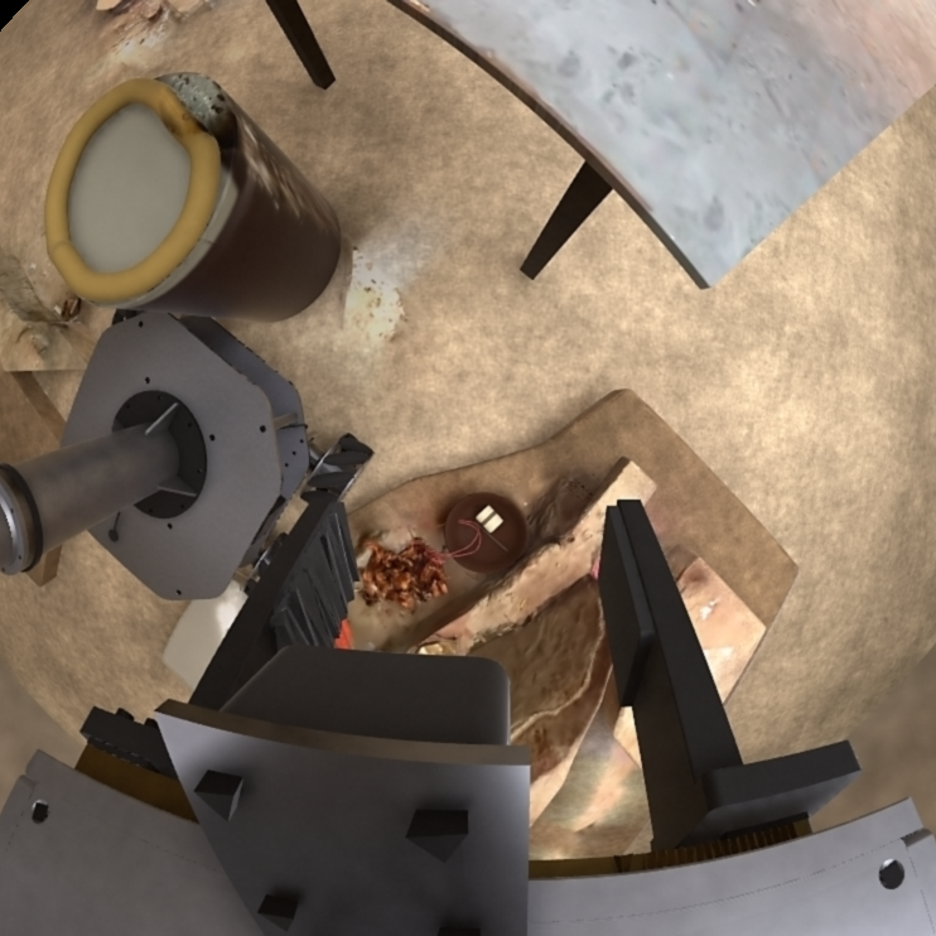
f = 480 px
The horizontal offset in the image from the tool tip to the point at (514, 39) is 1.0 centimeters to the right.
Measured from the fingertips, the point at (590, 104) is 21.9 centimeters away.
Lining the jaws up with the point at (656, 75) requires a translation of 8.6 centimeters to the right and 17.7 centimeters up.
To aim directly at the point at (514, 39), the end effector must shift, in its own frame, up.
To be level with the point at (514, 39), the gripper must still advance 15.8 centimeters.
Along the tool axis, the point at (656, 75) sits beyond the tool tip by 16.2 centimeters.
